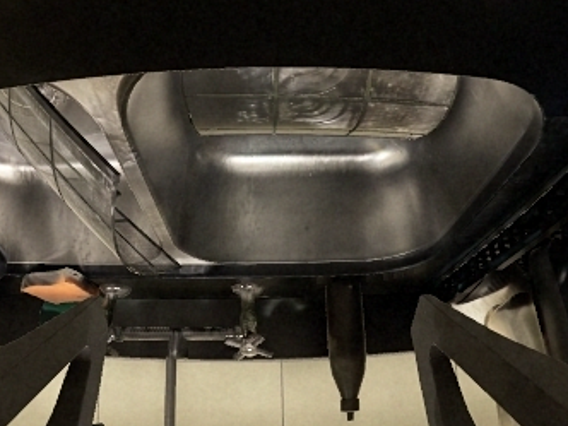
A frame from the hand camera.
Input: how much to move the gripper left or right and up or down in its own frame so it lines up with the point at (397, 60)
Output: To line the gripper up with the point at (397, 60) in its own frame, it should move 8.3 cm to the right and 4.8 cm up.
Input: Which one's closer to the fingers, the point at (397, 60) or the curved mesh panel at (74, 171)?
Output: The point at (397, 60) is nearest.
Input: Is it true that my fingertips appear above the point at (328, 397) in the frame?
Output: Yes.
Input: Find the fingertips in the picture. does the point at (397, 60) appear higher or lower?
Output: The point at (397, 60) is higher in the picture.
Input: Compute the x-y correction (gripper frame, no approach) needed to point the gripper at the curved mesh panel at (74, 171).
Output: It's 15.4 cm to the left and 5.7 cm down.
